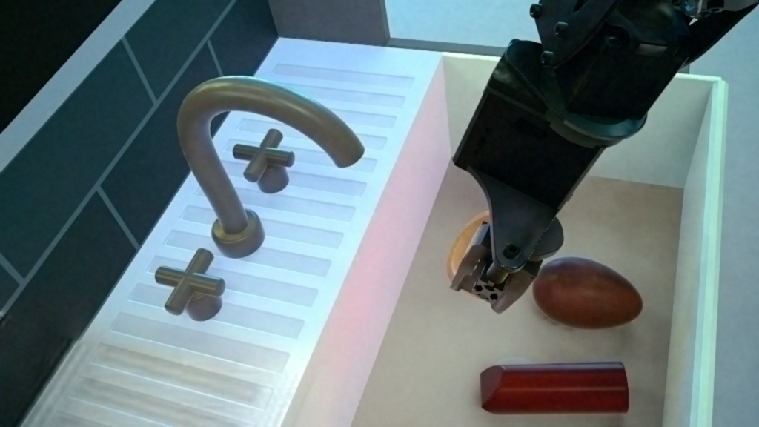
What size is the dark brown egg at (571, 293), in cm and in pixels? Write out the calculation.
True span ≈ 5.8 cm
Edges: (532, 293), (639, 293)
Apparent span = 639 - 532 = 107 px
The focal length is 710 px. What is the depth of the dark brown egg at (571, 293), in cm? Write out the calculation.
Distance = focal length * true span / apparent span = 710 * 5.8 / 107 = 38.5 cm
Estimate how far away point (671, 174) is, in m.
0.464
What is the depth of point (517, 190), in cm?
27.6
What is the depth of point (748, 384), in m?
0.834
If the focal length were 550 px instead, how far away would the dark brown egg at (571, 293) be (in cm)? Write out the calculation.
Distance = focal length * true span / apparent span = 550 * 5.8 / 107 = 29.8 cm
